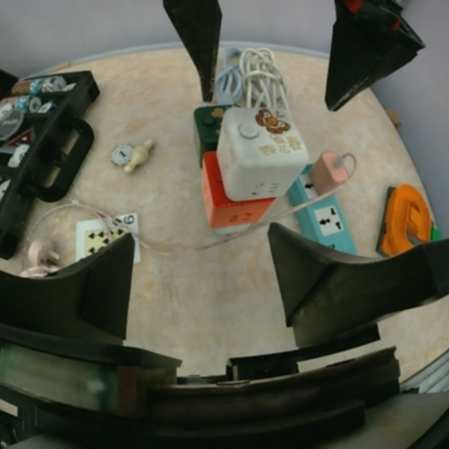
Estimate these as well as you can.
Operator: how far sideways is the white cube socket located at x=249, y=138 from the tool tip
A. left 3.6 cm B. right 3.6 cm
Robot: B
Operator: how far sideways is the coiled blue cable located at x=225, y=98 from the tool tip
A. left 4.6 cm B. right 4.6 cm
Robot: B
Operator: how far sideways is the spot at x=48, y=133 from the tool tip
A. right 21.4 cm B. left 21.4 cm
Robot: B
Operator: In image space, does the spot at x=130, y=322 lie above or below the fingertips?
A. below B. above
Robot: A
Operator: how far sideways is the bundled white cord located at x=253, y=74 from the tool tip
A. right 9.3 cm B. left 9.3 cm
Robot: A
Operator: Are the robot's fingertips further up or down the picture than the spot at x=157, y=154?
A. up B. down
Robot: B
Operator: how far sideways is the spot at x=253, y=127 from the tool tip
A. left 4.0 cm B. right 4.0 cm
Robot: B
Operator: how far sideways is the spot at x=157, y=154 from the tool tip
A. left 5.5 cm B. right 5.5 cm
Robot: A
